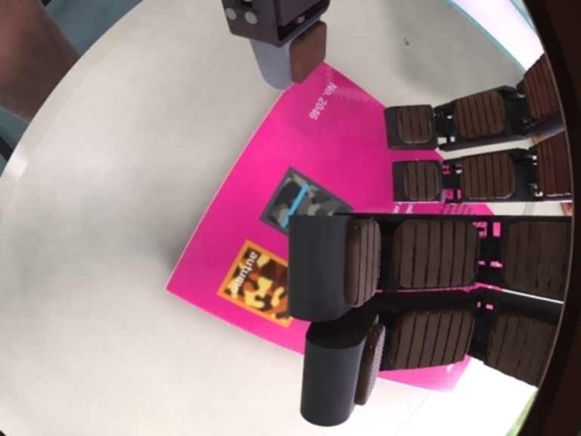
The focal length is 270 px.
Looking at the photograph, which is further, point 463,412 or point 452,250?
point 463,412

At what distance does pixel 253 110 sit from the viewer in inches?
6.10

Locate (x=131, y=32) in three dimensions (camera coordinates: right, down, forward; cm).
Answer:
(-11.3, -13.1, 13.2)

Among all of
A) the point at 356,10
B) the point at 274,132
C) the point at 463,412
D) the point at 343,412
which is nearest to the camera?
the point at 343,412

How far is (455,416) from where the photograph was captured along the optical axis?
21.0 centimetres

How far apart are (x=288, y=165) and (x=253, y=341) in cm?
11.0

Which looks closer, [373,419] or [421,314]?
[421,314]

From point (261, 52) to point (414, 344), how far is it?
0.10m

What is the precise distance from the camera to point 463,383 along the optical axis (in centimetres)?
20.9

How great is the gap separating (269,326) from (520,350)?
0.11 m

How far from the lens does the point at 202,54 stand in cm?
14.6

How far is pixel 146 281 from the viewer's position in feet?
0.46

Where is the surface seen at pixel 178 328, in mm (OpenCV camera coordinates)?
(-69, 68, 144)

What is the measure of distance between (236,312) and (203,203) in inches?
2.55

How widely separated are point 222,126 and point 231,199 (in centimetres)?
5.6

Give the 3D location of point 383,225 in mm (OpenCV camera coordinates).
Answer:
(28, 2, 76)

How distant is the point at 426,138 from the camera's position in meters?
0.10

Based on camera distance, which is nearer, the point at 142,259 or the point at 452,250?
the point at 452,250

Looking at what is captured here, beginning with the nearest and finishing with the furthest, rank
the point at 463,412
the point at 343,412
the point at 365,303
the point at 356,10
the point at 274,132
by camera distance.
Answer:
the point at 343,412
the point at 365,303
the point at 274,132
the point at 356,10
the point at 463,412

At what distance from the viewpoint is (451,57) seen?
20.0cm

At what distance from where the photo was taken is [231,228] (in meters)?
0.12

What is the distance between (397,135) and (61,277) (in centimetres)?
21.2

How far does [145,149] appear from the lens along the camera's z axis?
0.14m
